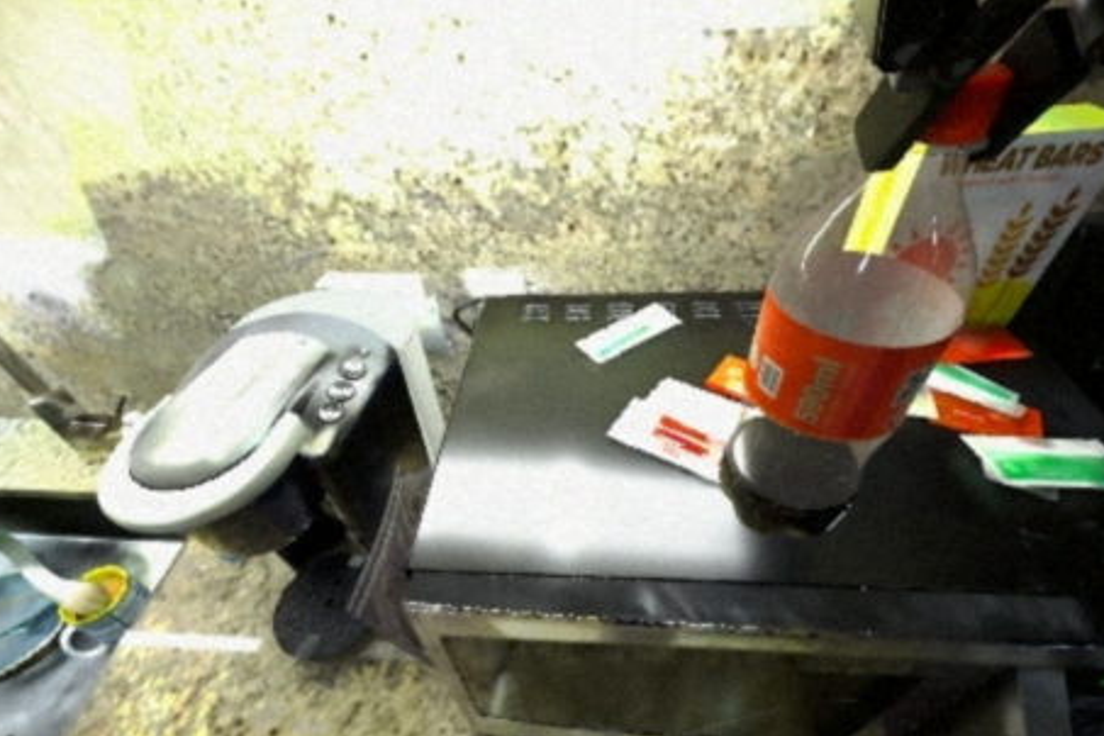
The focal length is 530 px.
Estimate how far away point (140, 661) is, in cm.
59.7
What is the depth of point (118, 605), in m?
0.712
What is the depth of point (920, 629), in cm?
28.1
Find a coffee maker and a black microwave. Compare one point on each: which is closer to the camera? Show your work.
Coffee maker: pixel (322, 391), depth ~ 43.9 cm
Black microwave: pixel (610, 625), depth ~ 29.4 cm
Depths: 29.4 < 43.9
Closer to the camera: black microwave
